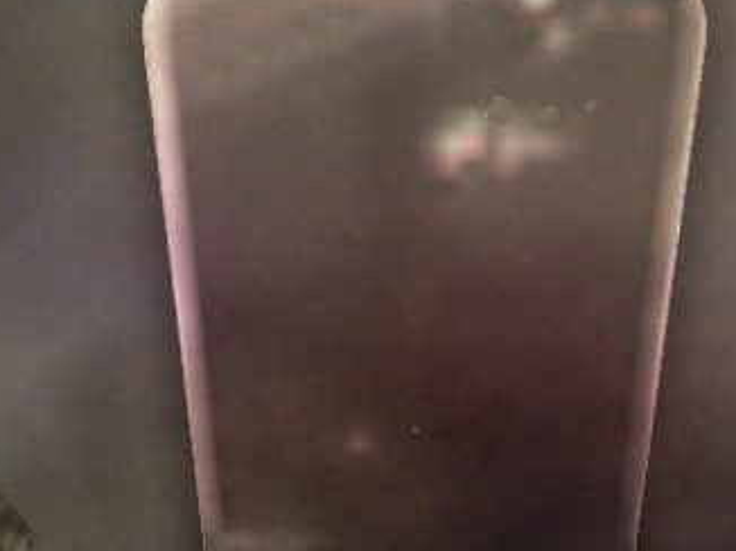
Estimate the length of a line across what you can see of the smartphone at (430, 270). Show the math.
Actual span ≈ 7.9 cm
Edge pixels: (171, 270), (675, 270)
Span in the image = 675 - 171 = 504 px
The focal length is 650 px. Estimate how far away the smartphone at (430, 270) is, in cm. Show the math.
Distance from the camera = focal length · actual span / span in the image = 650 · 7.9 / 504 = 10.2 cm
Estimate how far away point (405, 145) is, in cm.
9.5
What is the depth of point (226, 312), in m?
0.103
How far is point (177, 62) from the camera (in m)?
0.091
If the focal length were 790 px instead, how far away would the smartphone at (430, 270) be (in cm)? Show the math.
Distance from the camera = focal length · actual span / span in the image = 790 · 7.9 / 504 = 12.4 cm
